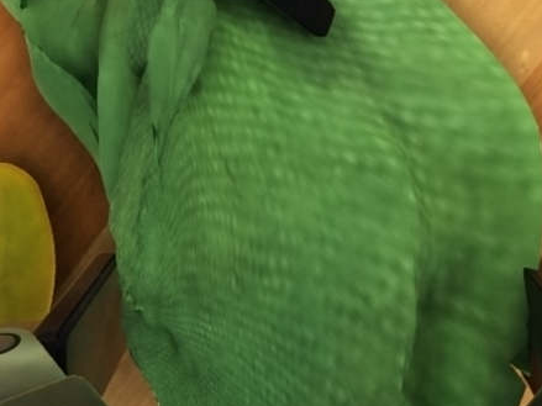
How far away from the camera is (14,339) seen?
10.3 centimetres

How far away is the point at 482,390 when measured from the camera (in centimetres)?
12.2

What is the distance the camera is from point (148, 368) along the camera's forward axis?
0.12m

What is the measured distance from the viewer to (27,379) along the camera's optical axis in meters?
0.09

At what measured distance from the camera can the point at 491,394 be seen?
0.12 meters

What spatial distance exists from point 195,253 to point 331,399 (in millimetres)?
36

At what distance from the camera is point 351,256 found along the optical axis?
0.12 metres

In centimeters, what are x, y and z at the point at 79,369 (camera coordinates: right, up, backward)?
(-3.4, -2.9, -11.7)

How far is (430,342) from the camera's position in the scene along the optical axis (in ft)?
0.43

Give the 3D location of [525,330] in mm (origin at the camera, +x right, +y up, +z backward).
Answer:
(51, -25, -124)

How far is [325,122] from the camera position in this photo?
122 mm
